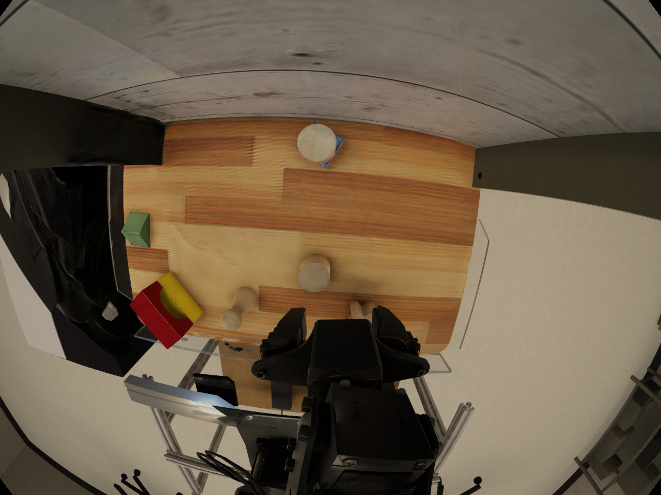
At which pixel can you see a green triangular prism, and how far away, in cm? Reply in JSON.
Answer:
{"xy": [136, 225], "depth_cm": 25.2}

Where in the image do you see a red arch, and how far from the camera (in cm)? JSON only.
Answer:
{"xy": [157, 319], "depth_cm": 22.8}

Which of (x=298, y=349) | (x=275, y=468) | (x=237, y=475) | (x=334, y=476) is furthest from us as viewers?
(x=275, y=468)

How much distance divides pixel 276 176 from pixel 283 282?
10.7cm

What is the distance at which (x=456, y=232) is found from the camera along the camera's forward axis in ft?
0.878

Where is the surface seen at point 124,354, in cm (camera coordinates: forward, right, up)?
(35.7, -34.9, -18.2)

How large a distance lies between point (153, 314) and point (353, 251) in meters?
0.209

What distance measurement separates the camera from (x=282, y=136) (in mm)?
245

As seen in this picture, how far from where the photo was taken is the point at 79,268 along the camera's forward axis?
0.974 ft

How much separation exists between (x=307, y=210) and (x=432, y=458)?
23.0 cm

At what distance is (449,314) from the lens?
0.291 m

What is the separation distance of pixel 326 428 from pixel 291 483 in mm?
26

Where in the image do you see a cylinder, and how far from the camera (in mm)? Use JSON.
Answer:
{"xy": [312, 148], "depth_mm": 192}

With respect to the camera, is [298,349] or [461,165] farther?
[461,165]

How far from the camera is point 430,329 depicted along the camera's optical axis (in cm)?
29.5

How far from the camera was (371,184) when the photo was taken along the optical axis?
0.256 m

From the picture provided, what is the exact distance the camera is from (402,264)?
0.905ft

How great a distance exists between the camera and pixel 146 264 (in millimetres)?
277

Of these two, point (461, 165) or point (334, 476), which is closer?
point (334, 476)

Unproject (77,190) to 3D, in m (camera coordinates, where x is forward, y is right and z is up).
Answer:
(0.260, -0.341, 0.077)
